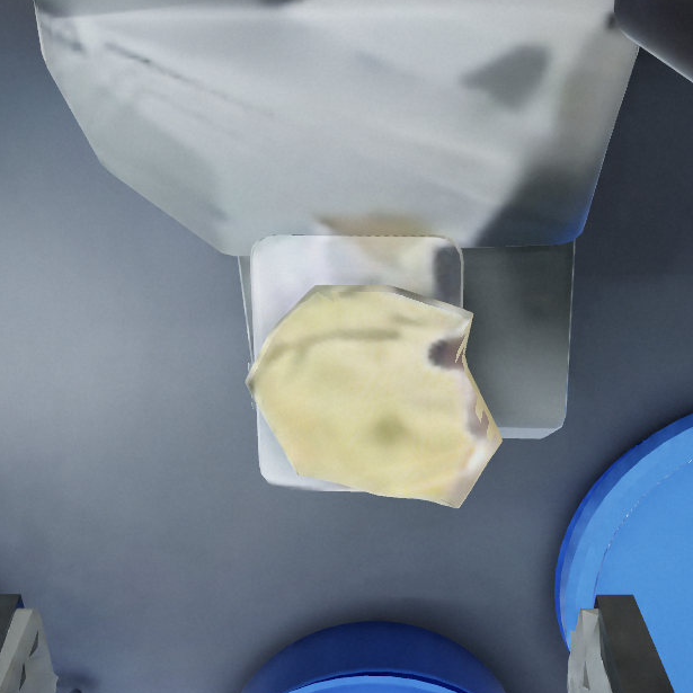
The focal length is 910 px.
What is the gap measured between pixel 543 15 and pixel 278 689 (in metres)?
0.167

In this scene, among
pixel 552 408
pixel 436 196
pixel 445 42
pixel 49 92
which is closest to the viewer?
pixel 445 42

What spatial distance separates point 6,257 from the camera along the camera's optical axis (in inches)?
8.37

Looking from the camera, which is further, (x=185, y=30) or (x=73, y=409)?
(x=73, y=409)

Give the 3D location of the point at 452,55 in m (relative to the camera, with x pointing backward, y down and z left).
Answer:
(-0.123, -0.040, -0.014)

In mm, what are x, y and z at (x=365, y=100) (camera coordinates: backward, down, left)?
(-129, -35, -3)

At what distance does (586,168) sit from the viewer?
0.461ft

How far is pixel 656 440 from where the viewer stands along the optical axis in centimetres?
21.5

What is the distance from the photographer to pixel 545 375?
0.172 meters

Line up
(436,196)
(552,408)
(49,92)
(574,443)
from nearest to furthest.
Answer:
1. (436,196)
2. (552,408)
3. (49,92)
4. (574,443)

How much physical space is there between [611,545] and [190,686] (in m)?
0.117

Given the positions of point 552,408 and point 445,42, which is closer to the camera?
point 445,42

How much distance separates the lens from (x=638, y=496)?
0.214 m

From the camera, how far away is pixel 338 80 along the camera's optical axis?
0.415ft

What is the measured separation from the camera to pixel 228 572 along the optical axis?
23.5 centimetres

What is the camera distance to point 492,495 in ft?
0.745

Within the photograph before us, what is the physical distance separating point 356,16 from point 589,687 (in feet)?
0.289

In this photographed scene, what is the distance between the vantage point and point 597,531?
21.7 cm

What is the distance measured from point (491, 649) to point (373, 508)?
0.051 meters

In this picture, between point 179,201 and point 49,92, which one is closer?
point 179,201

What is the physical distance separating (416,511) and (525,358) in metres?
0.072

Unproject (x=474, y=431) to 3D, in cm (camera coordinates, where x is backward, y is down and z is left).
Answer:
(-15.0, 1.4, -2.1)

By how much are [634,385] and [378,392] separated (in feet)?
0.310
